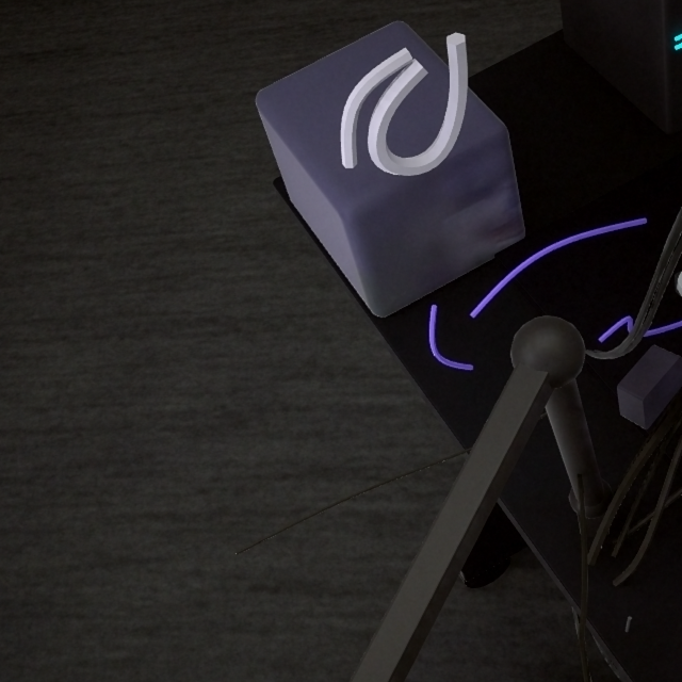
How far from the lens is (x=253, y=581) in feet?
6.35

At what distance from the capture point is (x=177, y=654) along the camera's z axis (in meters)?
1.89

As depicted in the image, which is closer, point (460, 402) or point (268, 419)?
point (460, 402)

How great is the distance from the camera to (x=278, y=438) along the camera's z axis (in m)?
2.08

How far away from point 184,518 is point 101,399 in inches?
11.90

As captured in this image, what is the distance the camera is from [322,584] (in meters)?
1.91

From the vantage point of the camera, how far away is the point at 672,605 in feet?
3.21

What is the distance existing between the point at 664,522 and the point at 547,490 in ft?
0.31

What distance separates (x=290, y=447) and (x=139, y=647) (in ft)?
1.26

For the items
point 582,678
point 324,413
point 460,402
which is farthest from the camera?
point 324,413

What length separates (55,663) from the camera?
1.92 metres

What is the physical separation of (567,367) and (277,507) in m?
1.34

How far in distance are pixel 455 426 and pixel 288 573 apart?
0.87 m

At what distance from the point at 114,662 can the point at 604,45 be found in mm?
1131

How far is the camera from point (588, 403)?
1106 millimetres

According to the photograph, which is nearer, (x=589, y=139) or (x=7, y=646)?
(x=589, y=139)

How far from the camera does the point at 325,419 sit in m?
2.09

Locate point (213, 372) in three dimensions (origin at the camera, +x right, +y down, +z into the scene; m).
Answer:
(-0.212, 0.052, 2.198)

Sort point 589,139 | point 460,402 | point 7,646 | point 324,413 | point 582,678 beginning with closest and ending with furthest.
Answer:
point 460,402
point 589,139
point 582,678
point 7,646
point 324,413

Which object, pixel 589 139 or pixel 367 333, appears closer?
pixel 589 139

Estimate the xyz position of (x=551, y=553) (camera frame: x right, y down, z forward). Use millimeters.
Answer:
(164, 166, 1028)

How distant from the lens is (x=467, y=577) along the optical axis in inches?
69.49

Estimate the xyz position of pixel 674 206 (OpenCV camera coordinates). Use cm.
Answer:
(30.3, -12.3, 120.1)
